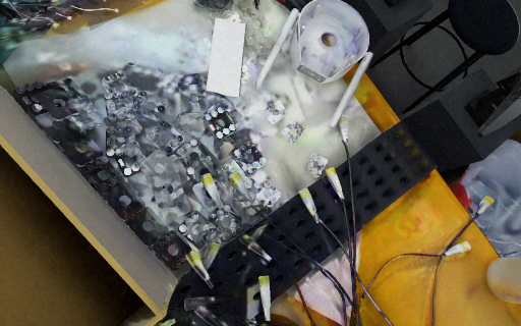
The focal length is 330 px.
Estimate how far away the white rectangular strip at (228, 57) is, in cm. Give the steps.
Actual size ~ 5.2 cm
Endpoints: (210, 55), (242, 59)
Size in the image = sqrt((242 - 210)**2 + (59 - 55)**2) = 32 px
Depth = focal length * actual size / size in the image = 330 * 5.2 / 32 = 53.6 cm
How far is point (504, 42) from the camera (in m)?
1.146
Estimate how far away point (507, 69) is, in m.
1.750
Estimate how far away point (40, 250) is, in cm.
41.2
